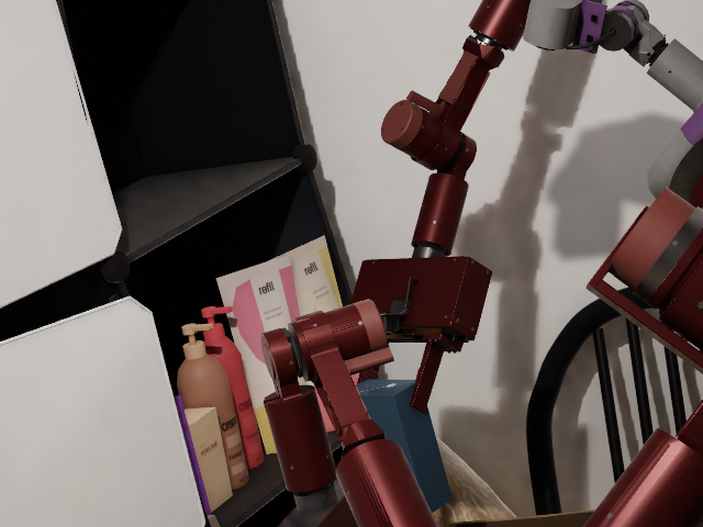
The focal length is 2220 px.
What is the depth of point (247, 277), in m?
2.736
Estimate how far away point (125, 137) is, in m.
2.918
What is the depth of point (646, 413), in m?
2.708
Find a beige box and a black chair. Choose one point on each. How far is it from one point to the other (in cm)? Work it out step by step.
Beige box: at (212, 445), depth ≈ 261.5 cm
Black chair: at (538, 411), depth ≈ 278.4 cm
Gap in the image plane ≈ 40.0 cm
Depth gap = 278.4 - 261.5 = 16.9 cm
Straight-line distance = √(gap in the image plane² + depth gap²) = √(40.0² + 16.9²) = 43.4 cm
